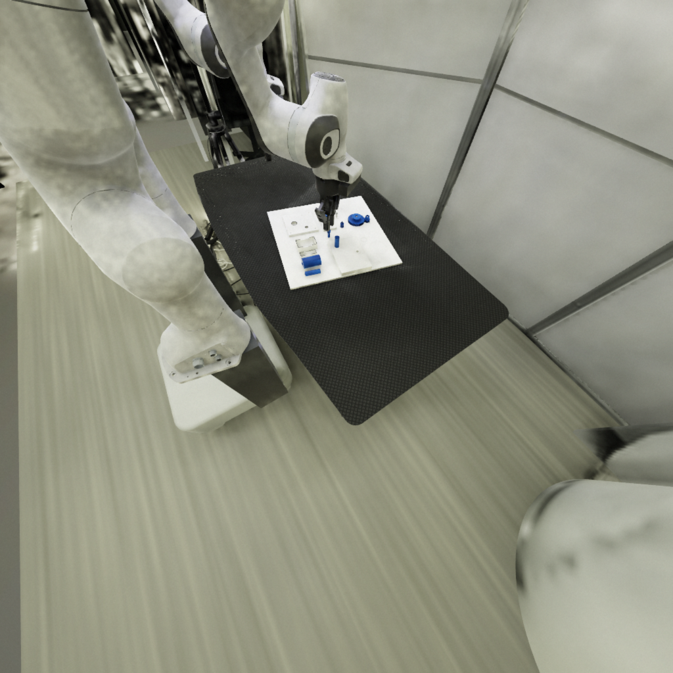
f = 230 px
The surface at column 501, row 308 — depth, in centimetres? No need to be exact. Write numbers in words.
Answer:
seventy centimetres
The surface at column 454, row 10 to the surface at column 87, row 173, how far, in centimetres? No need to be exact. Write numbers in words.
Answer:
one hundred fifty centimetres
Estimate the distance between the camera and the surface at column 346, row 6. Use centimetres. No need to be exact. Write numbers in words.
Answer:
one hundred three centimetres
